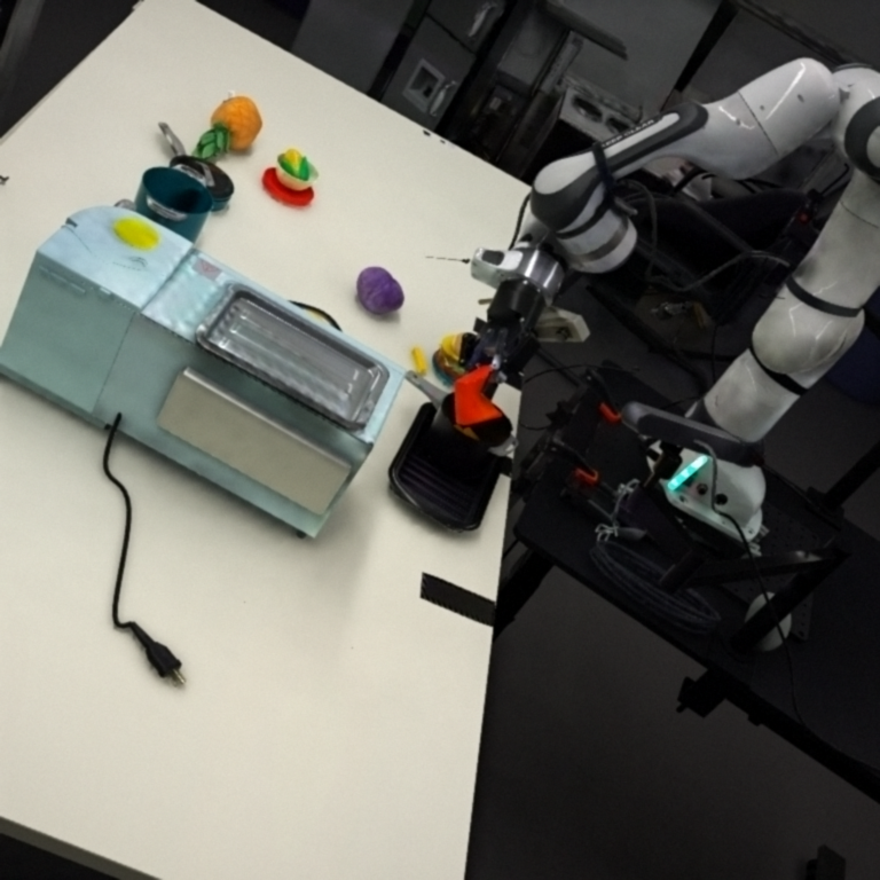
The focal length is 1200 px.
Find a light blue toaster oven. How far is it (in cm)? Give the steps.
Position in the image: (132, 301)
Edges: (29, 268), (368, 455)
Size in pixels = √((368 − 29)² + (455 − 268)²) = 387 px
Physical size ≈ 44.8 cm
Depth = focal length × physical size / size in pixels = 1200 × 44.8 / 387 = 138.9 cm
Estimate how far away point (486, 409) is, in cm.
168.1
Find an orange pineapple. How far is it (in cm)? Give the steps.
Position in the image: (238, 114)
Edges: (210, 121), (250, 143)
Size in pixels = √((250 − 210)² + (143 − 121)²) = 46 px
Physical size ≈ 7.8 cm
Depth = focal length × physical size / size in pixels = 1200 × 7.8 / 46 = 203.5 cm
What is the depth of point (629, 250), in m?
1.686
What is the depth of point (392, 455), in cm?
177.0
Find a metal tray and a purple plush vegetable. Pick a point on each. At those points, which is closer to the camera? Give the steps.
Metal tray: pixel (233, 312), depth ≈ 149.0 cm
Purple plush vegetable: pixel (371, 292), depth ≈ 197.3 cm
Depths: 149.0 < 197.3
Closer: metal tray
